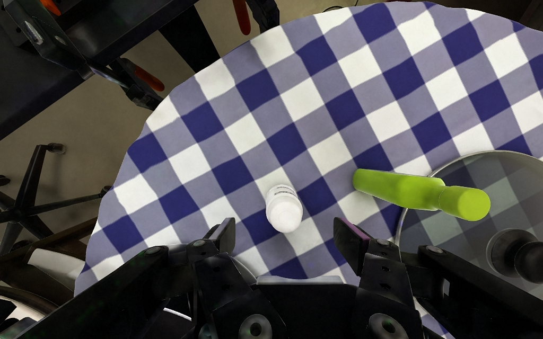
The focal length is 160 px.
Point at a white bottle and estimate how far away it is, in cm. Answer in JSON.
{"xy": [286, 207], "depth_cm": 15.4}
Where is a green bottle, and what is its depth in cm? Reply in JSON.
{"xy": [367, 183], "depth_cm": 18.7}
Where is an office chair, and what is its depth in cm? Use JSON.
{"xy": [22, 207], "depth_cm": 81.8}
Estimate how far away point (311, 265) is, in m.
0.229
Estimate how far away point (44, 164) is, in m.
0.973
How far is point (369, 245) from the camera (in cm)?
7.8
